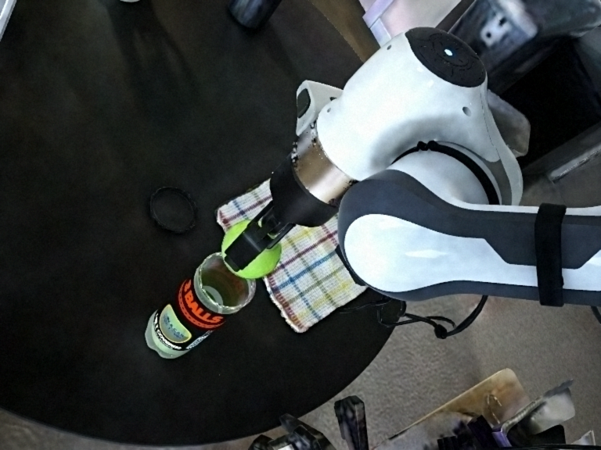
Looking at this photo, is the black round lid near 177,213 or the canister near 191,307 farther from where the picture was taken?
The black round lid
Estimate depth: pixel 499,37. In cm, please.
Approximately 227.6 cm
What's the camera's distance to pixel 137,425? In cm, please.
Approximately 92.7 cm
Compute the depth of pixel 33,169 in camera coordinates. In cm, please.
Approximately 101.8 cm
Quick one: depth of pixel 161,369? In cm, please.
Approximately 97.9 cm
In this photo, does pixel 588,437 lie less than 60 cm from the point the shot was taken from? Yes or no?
No
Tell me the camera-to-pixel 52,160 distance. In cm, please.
Approximately 103.9 cm
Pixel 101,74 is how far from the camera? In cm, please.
Approximately 115.5 cm
